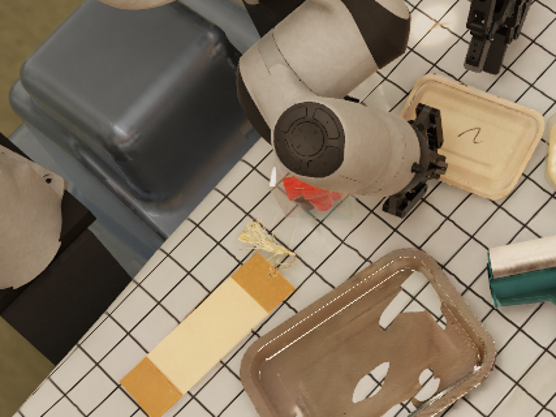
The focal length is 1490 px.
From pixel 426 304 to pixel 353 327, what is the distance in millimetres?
84

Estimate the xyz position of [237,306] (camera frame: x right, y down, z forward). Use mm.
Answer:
(-44, 110, 1692)

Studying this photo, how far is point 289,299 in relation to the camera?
168.1 centimetres

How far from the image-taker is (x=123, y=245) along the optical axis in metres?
2.184

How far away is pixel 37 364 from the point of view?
2.581 meters

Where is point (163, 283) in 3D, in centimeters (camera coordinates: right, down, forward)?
(-13.0, 8.5, 173.1)

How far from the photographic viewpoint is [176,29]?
1.857 meters

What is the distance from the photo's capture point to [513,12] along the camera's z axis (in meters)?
1.685

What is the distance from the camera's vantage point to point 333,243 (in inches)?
66.87

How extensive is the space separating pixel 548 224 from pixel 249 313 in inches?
13.71

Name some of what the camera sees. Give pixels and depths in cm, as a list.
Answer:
- lint roller (524, 269): 157.0 cm
- tray (305, 353): 164.3 cm

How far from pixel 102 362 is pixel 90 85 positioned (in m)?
0.356

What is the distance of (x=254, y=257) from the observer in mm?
1714

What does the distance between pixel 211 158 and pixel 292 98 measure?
597 millimetres

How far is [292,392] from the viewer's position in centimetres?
162.7
